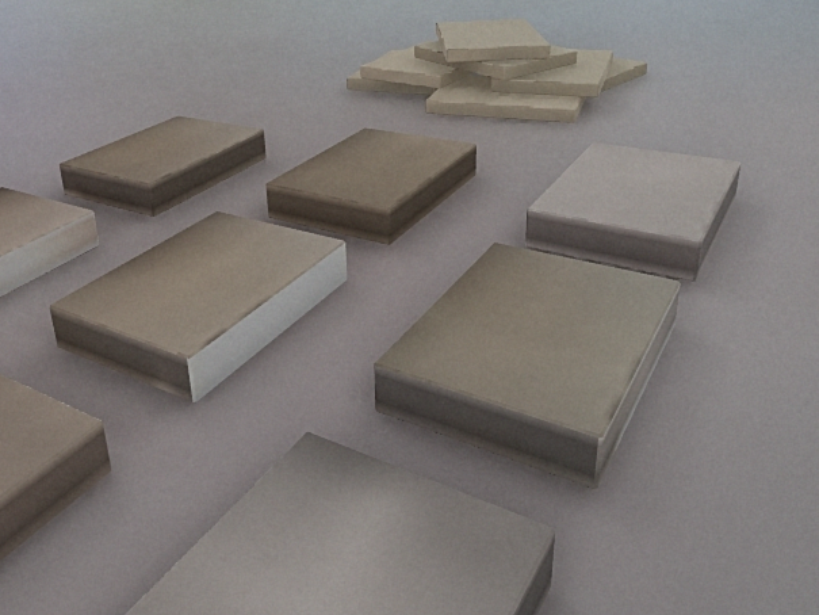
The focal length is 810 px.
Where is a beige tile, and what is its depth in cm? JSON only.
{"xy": [593, 352], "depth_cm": 13.5}
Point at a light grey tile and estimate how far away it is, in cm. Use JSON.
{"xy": [593, 220], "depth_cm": 18.2}
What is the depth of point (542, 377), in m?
0.129
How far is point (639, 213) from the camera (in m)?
0.183
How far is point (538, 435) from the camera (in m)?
0.122
